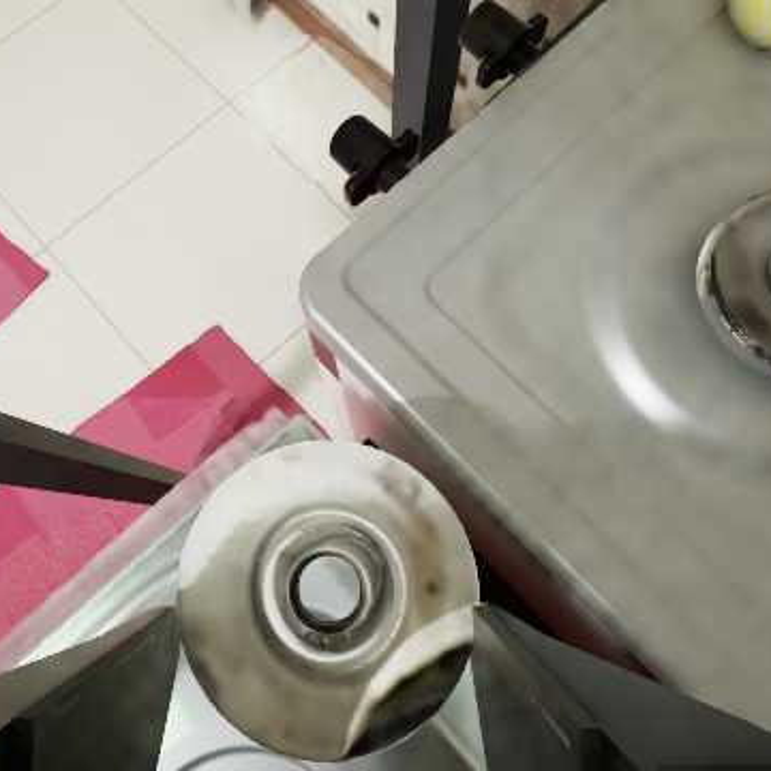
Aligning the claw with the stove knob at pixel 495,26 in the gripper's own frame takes 7.1 cm right and 24.2 cm up.
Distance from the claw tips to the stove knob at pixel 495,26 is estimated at 27.5 cm.
